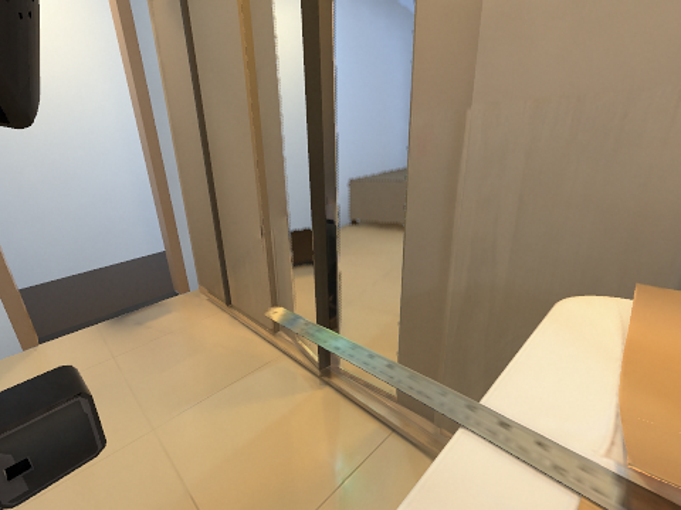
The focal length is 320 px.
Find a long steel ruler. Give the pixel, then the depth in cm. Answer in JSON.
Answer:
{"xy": [487, 420], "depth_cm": 28.0}

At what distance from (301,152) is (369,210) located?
1.070 feet

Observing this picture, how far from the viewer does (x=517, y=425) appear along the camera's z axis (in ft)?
0.906

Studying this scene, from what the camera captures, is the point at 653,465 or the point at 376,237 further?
the point at 376,237

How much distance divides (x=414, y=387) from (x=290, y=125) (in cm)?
104.1

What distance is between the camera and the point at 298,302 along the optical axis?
4.587 ft

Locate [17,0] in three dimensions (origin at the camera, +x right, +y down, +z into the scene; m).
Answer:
(-0.242, -0.191, 0.209)

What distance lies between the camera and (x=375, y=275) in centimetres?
108.2

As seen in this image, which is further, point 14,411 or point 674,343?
point 674,343

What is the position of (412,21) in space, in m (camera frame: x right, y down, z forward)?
(0.160, -0.557, 0.805)

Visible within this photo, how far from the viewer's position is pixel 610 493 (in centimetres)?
23.0

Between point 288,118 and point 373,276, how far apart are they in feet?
2.071

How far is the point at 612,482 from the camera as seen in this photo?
237 millimetres

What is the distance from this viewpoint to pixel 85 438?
149mm

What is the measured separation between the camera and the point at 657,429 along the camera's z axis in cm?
27.0

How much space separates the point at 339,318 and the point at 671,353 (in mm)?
947

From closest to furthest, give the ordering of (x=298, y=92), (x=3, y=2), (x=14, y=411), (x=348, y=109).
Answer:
(x=14, y=411) < (x=3, y=2) < (x=348, y=109) < (x=298, y=92)

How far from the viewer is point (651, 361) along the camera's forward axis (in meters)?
0.351
